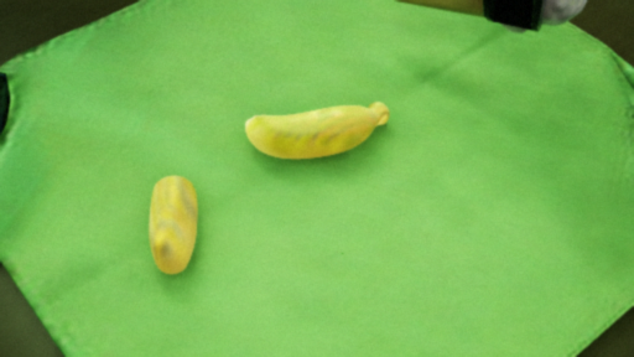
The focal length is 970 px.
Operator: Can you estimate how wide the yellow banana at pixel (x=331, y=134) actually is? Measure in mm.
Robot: approximately 20 millimetres
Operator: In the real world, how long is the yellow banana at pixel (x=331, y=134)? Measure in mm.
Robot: approximately 56 millimetres
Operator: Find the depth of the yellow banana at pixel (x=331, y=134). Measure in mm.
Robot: approximately 415 millimetres
